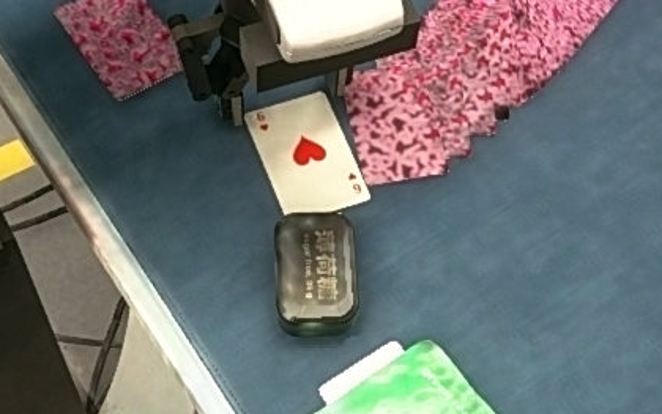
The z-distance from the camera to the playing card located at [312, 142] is 78.6 cm.
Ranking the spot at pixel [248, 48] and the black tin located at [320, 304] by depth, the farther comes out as the black tin located at [320, 304].
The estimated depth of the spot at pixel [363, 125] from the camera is 79.5 cm.
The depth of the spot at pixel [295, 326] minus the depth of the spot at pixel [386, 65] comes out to -11.1 cm.
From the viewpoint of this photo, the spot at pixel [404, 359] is 71.6 cm away.
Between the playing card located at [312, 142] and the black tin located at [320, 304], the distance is 12.7 cm.
